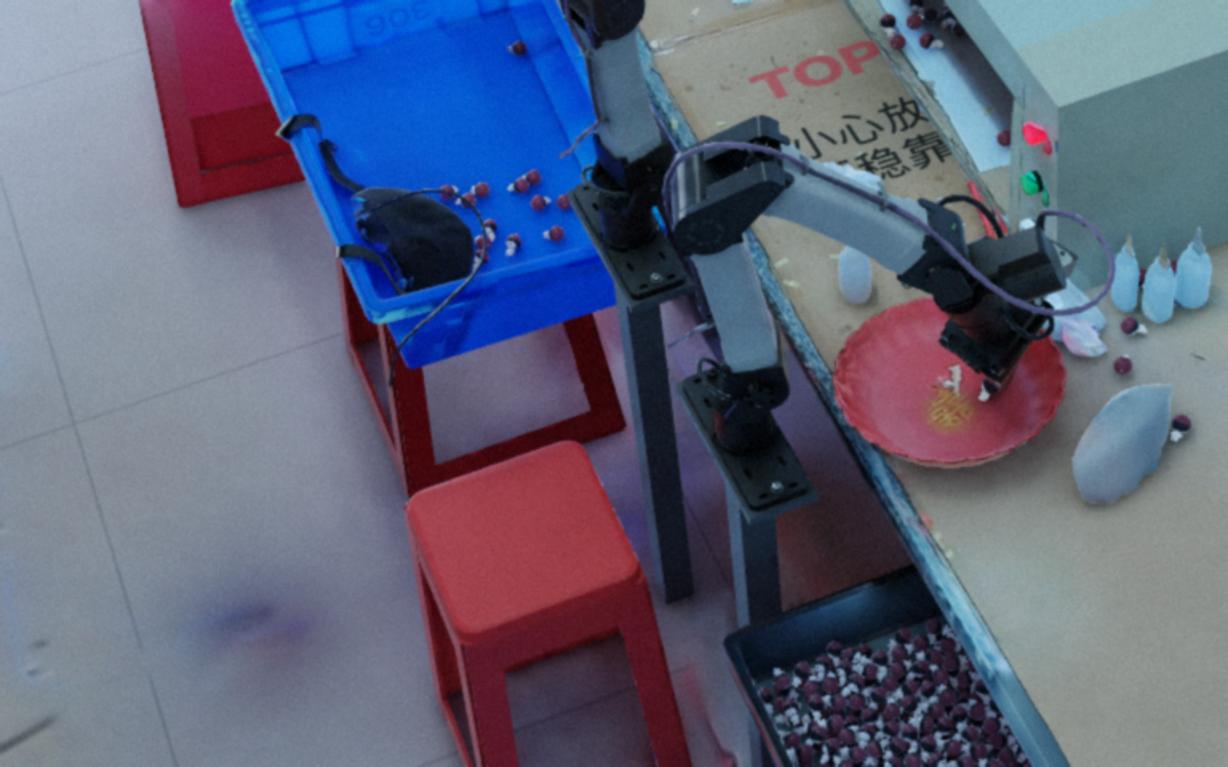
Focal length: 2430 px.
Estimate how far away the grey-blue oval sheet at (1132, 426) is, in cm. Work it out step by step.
Physical size ~ 14.0 cm
Edge pixels: (1094, 503), (1153, 385)
Size in the image = sqrt((1153 - 1094)**2 + (503 - 385)**2) = 132 px
Distance from the camera = focal length * physical size / size in the image = 2430 * 14.0 / 132 = 257.7 cm
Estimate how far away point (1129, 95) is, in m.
2.575
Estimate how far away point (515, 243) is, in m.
3.203
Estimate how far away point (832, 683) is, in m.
2.702
